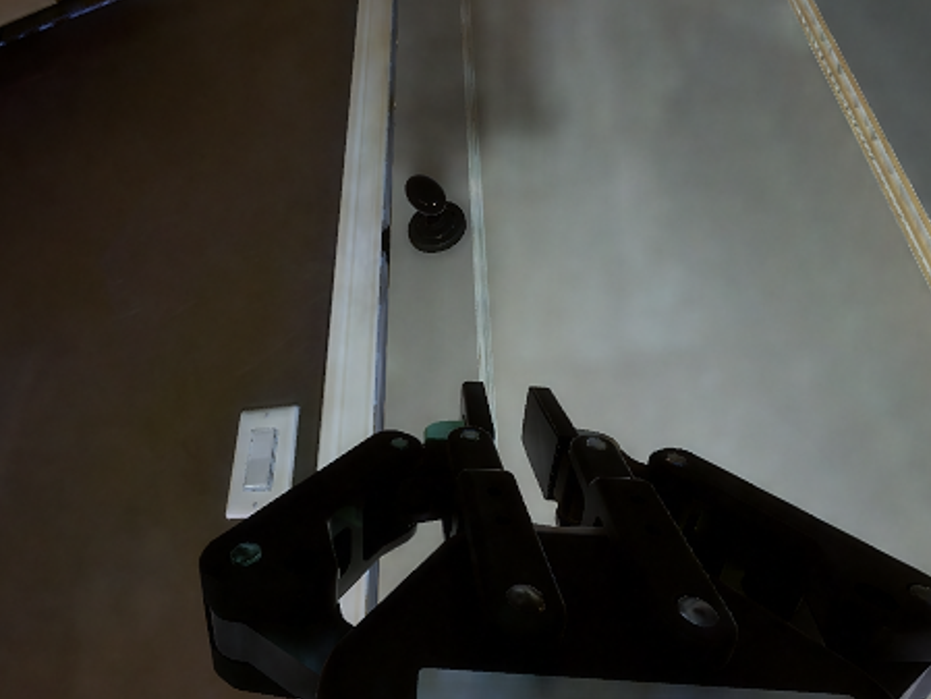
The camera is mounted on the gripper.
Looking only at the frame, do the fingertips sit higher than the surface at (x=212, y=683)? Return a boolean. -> True.
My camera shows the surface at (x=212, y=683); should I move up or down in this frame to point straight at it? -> Down.
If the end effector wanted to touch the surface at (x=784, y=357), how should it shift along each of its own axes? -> 283mm to the right / 71mm down / 253mm forward.
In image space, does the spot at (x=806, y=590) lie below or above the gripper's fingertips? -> Below.
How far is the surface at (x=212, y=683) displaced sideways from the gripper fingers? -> 218mm to the left.
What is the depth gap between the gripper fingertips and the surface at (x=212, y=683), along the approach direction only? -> 147mm.
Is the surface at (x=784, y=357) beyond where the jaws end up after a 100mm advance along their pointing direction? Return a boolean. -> True
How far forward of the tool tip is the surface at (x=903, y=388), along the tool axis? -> 213mm.
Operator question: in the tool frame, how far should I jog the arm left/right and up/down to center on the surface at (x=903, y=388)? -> 353mm to the right / 82mm down.
